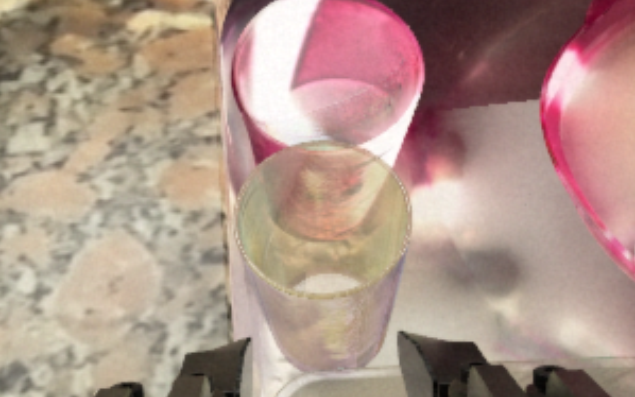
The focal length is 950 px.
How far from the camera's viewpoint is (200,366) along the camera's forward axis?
0.644 ft

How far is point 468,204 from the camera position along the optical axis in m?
0.489

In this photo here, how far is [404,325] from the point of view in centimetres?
45.7

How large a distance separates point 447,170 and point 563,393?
0.350 m

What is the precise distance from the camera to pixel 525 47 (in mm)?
514

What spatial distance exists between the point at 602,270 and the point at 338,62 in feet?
0.538

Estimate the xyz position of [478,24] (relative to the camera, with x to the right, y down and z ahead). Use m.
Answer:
(0.084, -0.091, 0.496)

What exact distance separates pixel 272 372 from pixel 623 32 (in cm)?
23.6

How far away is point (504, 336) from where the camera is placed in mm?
453

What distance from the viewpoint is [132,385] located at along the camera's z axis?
17.0cm

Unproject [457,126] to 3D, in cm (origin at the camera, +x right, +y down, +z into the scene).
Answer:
(7.5, -3.9, 51.3)

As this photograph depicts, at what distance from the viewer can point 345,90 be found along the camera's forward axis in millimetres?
473

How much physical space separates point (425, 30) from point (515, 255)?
0.411 feet

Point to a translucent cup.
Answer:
(313,304)

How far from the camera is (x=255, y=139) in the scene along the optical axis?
16.10 inches
